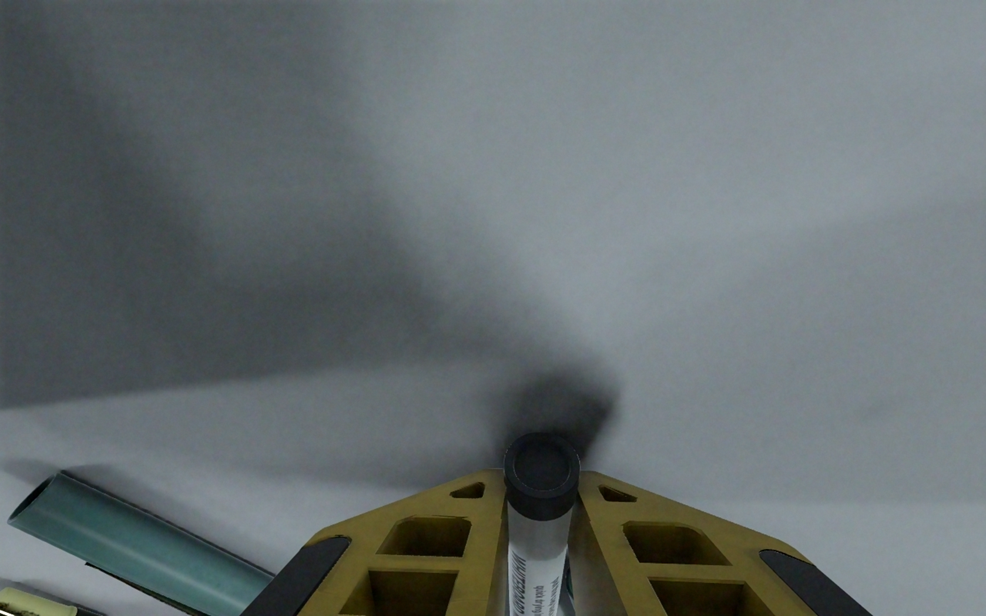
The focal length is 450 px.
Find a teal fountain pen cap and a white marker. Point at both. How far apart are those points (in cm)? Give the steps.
Teal fountain pen cap: at (137, 557), depth ~ 10.0 cm
White marker: at (527, 463), depth ~ 7.9 cm
Difference in the image plane ~ 8.9 cm
Depth difference = 10.0 - 7.9 = 2.1 cm
Distance = sqrt(difference in the image plane**2 + depth difference**2) = sqrt(8.9**2 + 2.1**2) = 9.1 cm
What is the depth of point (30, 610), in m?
0.14
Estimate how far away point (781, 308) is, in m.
0.06
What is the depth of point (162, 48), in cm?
4.6
